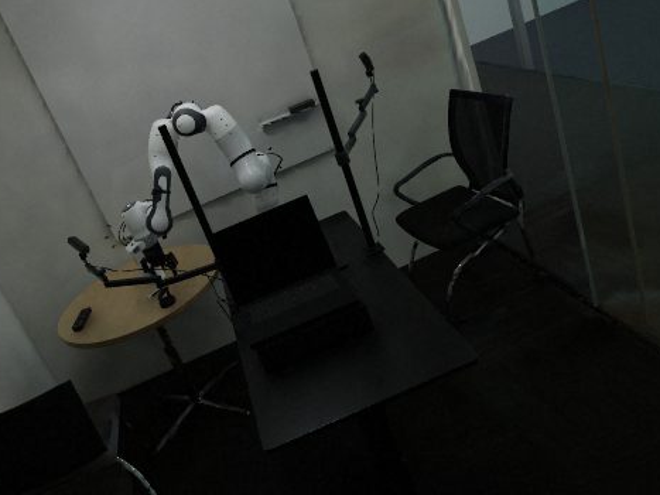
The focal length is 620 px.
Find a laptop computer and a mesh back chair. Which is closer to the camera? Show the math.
Laptop computer: pixel (303, 287), depth ≈ 201.0 cm
Mesh back chair: pixel (474, 139), depth ≈ 296.3 cm
Depths: 201.0 < 296.3
Answer: laptop computer
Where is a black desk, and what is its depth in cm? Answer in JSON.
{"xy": [354, 350], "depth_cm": 181.6}
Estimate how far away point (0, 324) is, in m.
2.900
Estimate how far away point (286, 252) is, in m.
2.061
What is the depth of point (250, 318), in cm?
195.5
